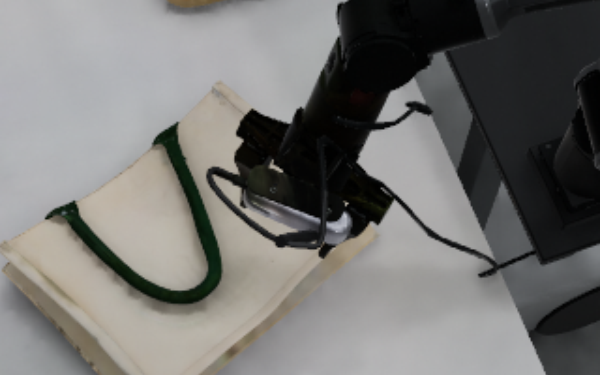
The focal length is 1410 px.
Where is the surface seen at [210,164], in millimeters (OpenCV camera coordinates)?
(-92, -24, 1477)

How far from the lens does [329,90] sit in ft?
3.625

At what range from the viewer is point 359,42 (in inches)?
41.42

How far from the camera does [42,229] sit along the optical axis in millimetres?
1411

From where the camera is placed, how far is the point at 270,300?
139.6 centimetres

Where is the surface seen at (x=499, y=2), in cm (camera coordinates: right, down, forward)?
(14.8, -13.7, 103.9)

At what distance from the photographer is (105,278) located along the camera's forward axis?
1.399 m

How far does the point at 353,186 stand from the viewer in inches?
46.72

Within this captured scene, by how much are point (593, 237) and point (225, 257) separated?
376mm

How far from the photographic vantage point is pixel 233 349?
1444 mm

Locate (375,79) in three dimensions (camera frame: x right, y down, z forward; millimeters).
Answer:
(58, -82, 1072)

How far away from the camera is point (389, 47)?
3.438 ft

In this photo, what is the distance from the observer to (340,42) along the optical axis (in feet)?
3.617

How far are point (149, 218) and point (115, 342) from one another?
0.510ft
